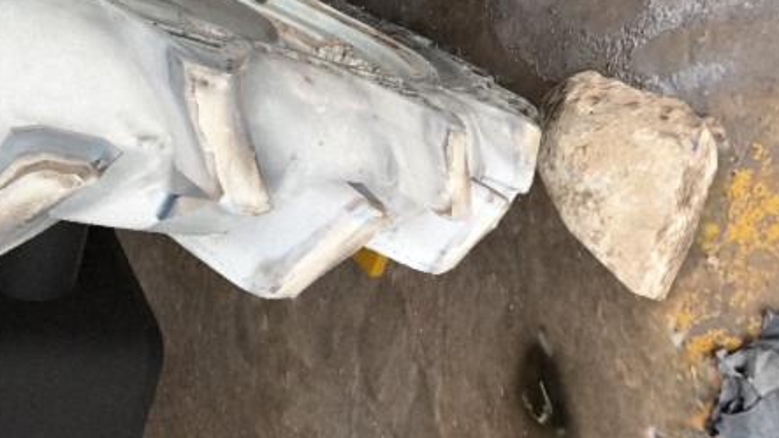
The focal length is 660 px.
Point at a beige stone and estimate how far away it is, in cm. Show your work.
Position in the image: (635, 217)
Opposite edges: (588, 249), (645, 90)
Size in the image = √((645 − 588)² + (249 − 90)²) = 169 px
True size ≈ 15.2 cm
Depth = focal length × true size ÷ size in the image = 660 × 15.2 ÷ 169 = 59.4 cm
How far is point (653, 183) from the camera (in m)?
0.544
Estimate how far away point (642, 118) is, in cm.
56.9
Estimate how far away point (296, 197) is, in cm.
34.8
